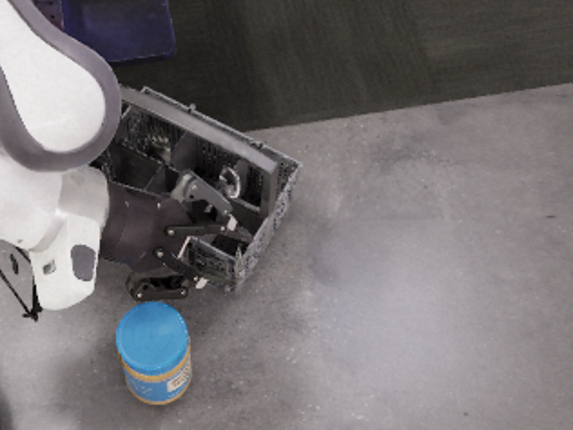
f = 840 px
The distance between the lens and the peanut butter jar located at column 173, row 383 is 0.891 m.
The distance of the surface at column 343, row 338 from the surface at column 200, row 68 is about 1.505 m.
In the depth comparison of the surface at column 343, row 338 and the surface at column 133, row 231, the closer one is the surface at column 133, row 231.
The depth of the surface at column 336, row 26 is 2.470 m.
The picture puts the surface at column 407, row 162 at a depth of 1.123 m.
